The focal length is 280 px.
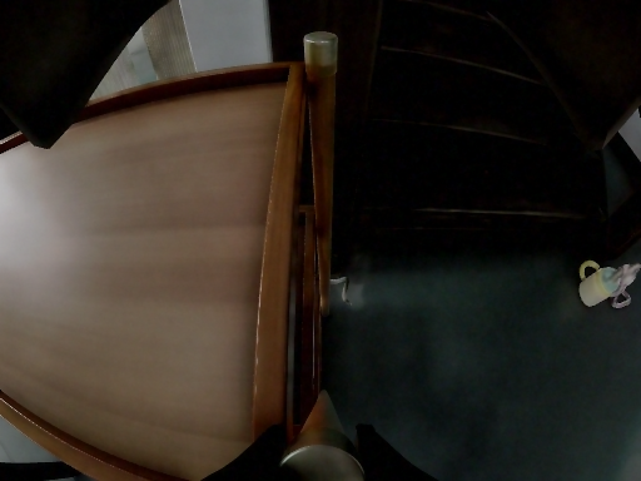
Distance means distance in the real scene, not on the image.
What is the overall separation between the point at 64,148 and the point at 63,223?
116 millimetres

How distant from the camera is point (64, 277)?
5.01 inches

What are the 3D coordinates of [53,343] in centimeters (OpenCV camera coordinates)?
(-15.7, 6.1, 10.7)

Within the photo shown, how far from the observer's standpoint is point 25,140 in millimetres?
213

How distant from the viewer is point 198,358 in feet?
0.359

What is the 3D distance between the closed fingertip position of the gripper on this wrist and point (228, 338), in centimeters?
5.9

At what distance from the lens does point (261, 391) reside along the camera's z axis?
0.089 metres

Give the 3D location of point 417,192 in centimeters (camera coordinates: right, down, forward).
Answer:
(30.1, -15.0, 84.0)

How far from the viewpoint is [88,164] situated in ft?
0.577

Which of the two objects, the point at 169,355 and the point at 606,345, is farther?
the point at 606,345

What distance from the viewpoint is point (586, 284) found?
766 millimetres

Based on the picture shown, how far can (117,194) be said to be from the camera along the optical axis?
157 millimetres

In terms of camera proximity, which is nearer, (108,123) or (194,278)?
(194,278)

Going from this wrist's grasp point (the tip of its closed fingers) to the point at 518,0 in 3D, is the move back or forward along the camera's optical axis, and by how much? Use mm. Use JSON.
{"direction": "back", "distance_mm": 68}

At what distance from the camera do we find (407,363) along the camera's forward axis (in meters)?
0.724

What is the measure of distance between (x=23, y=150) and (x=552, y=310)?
1.413 metres

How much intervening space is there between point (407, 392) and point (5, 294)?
0.832 m

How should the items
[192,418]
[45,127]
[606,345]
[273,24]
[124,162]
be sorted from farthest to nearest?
[606,345]
[273,24]
[124,162]
[192,418]
[45,127]

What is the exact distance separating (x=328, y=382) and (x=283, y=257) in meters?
0.698

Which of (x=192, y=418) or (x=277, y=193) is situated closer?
(x=192, y=418)

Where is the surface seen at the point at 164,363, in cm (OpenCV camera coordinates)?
(-7.1, 5.6, 10.7)

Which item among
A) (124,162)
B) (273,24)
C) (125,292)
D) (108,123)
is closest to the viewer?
(125,292)

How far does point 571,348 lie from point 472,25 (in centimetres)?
135.5

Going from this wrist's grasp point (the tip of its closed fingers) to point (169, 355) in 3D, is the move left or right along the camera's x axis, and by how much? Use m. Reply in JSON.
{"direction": "left", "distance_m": 0.069}

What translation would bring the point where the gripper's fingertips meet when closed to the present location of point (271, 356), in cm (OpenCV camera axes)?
(-1.8, -2.2, 2.0)

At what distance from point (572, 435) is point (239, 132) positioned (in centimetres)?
124.4

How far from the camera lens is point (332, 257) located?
0.750m
